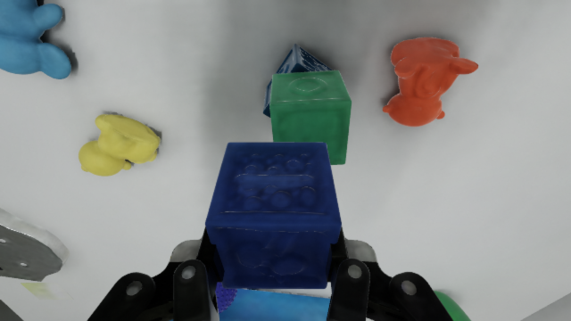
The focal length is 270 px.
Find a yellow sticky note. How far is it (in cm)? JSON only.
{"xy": [49, 288], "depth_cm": 55.5}
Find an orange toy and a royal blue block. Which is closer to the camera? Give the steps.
Orange toy: pixel (421, 91), depth ≈ 24.4 cm
Royal blue block: pixel (285, 187), depth ≈ 11.9 cm
Comparison: 11.9 < 24.4
Closer to the camera: royal blue block
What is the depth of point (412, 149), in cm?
33.4
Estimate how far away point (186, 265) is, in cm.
10.2
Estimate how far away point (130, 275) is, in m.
0.099
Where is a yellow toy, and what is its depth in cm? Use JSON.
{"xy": [105, 153], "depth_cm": 30.3}
